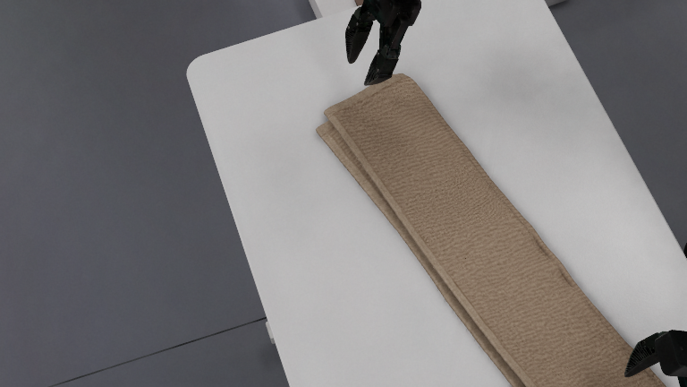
The actual distance between the spot at pixel [485, 366] and the spot at pixel [289, 313] is close to 0.3 m.
From where the picture was taken, the folded brown towel seen at [466, 262] is about 2.3 m away.
The 3D distance between the folded brown towel seen at [466, 262] and the spot at pixel [156, 284] comes to 1.2 m.
The distance between the lens and the spot at pixel [458, 72] is 2.5 m.
Looking through the camera, the spot at pixel [156, 284] is about 3.3 m away.
